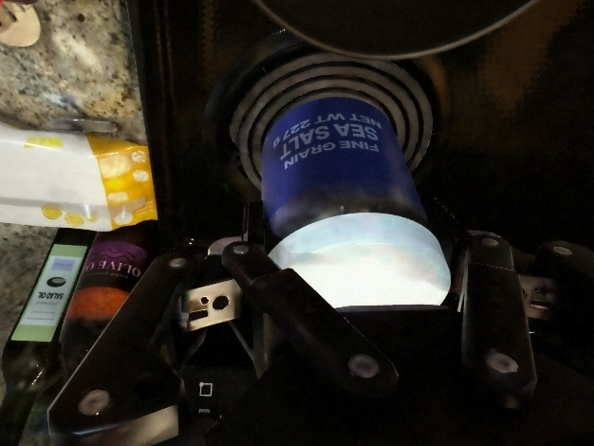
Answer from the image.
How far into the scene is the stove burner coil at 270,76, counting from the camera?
31.5 centimeters
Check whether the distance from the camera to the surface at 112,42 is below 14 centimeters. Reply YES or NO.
NO
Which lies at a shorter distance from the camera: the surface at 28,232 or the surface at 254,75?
the surface at 254,75
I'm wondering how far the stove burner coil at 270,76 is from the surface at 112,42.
15.8 centimeters
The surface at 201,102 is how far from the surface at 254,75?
5.3 centimeters
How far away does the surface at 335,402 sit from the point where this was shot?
7.5 centimeters
